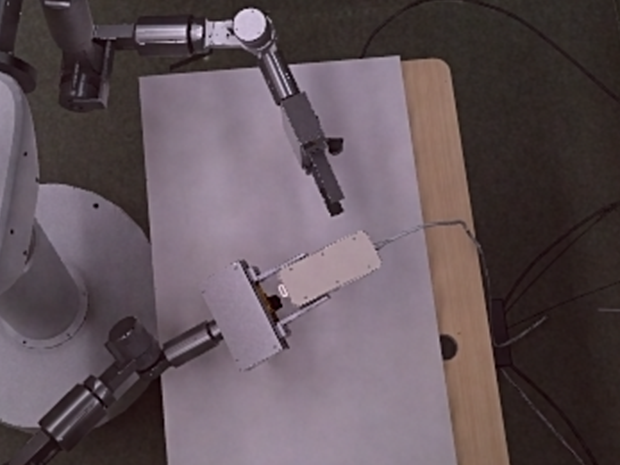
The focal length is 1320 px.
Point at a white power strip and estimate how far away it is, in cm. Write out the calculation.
Location: (351, 265)
Edge pixels: (322, 248), (341, 287)
Size in the image = √((341 − 322)² + (287 − 248)²) = 43 px
Physical size ≈ 7.1 cm
Distance from the camera = focal length × physical size ÷ size in the image = 1320 × 7.1 ÷ 43 = 218.0 cm
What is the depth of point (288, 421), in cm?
230.4
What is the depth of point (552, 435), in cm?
290.7
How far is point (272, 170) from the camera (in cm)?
242.6
